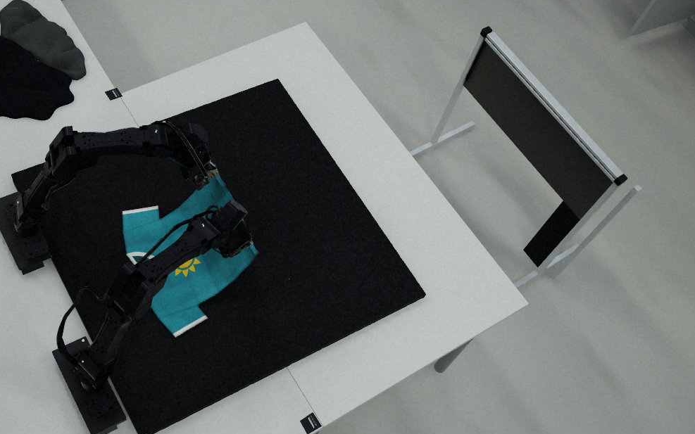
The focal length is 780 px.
Operator: I want to know how far the dark towels at x=15, y=77 is from the camera. Use meters. No need to be exact. Number only.
Robot: 2.7
Operator: Quick one: the spot at x=526, y=198 or the spot at x=198, y=104, which is farther out from the camera?
Robot: spot at x=526, y=198
Operator: the depth at the spot at x=34, y=222? Use meters. No need to be exact. Number only.
Robot: 2.2
Operator: How far does the camera sit from the spot at x=82, y=312? Use meters. No need to be exact. Number only.
Robot: 2.3
Operator: Which is nearer to us in this shot, the spot at x=539, y=211 or the spot at x=189, y=238?
Robot: spot at x=189, y=238
Operator: Camera distance of the spot at x=600, y=165? Use meters. No need to be exact. Number only.
Robot: 2.9
